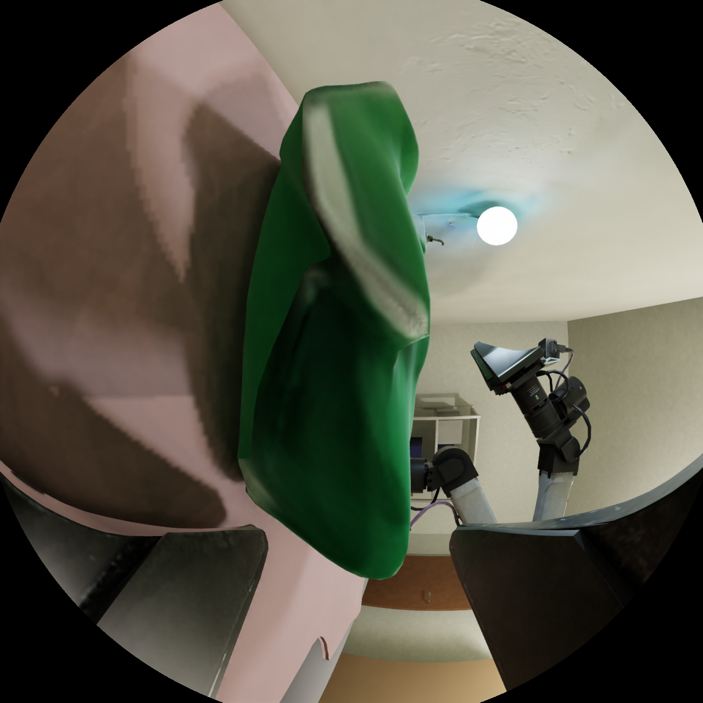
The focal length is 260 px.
Question: What depth would a depth sensor at the camera report for the crumpled green cloth at column 336, row 444?
Answer: 6.8 centimeters

Question: Tell me by how much the glowing lamp at column 495, row 229 is farther from the camera than point column 174, row 124.
Answer: 28.7 centimeters

Question: Would you say point column 267, row 357 lies more than 12 centimeters from where the camera is? Write 1 for yes and 0 for no.
Answer: 0

Question: Point column 582, row 449 farther than point column 321, row 422 by?
Answer: 20.5 centimeters

Question: Depth reading at point column 364, row 399?
Answer: 6.9 centimeters

Question: What's the camera depth reading for point column 325, row 393?
Answer: 6.8 centimeters

Question: the depth at point column 391, row 485?
Answer: 7.0 centimeters

